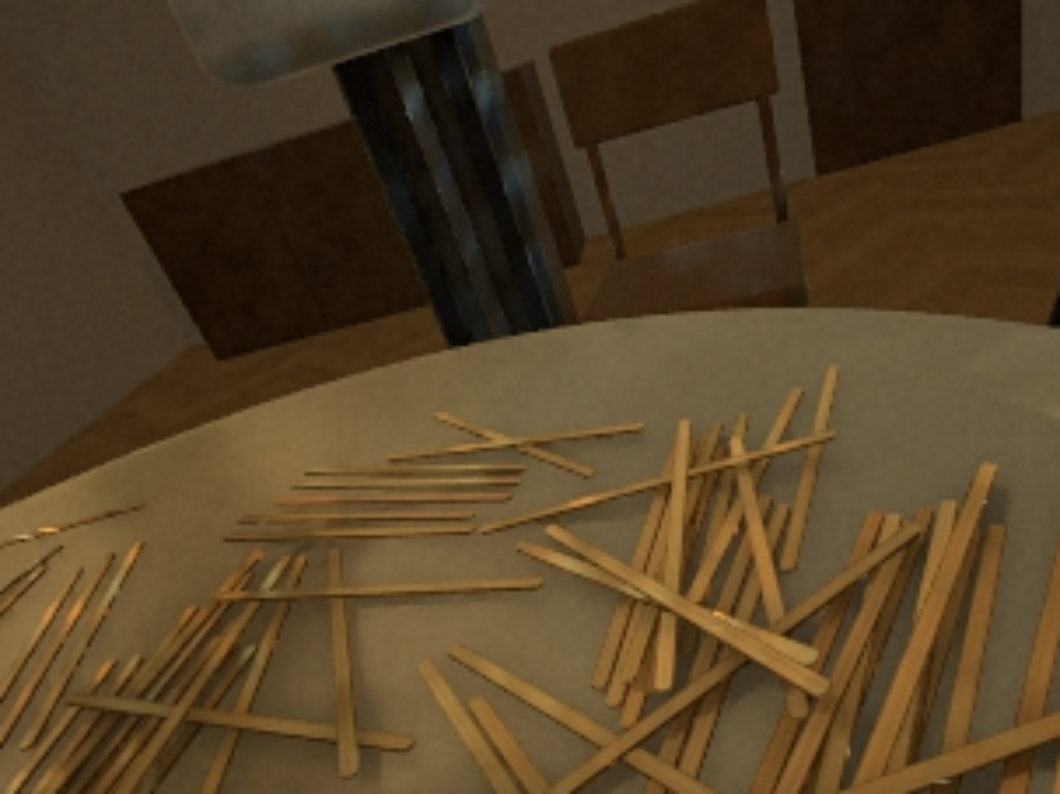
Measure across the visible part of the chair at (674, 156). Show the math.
Actual size ~ 33.9 cm
Edges: (591, 167), (775, 145)
Size in pixels = sqrt((775 - 591)**2 + (167 - 145)**2) = 185 px
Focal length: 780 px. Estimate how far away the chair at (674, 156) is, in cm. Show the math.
Depth = focal length * actual size / size in pixels = 780 * 33.9 / 185 = 142.9 cm
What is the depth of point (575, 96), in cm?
139.5
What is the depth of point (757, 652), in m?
0.182
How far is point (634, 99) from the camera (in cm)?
138.6
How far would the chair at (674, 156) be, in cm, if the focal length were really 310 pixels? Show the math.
Depth = focal length * actual size / size in pixels = 310 * 33.9 / 185 = 56.8 cm
